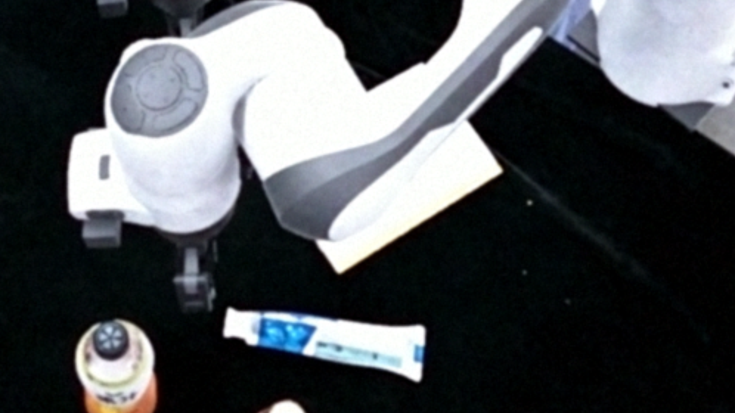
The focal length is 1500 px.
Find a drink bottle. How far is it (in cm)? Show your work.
Pixel: (133, 396)
Endpoints: (81, 380), (153, 374)
Span in the image = sqrt((153 - 81)^2 + (380 - 374)^2) = 72 px
Physical span: about 6.5 cm
Depth = focal length * physical span / span in the image = 1500 * 6.5 / 72 = 135.4 cm
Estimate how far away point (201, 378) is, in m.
1.47
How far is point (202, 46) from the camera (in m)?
1.04
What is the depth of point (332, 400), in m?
1.47
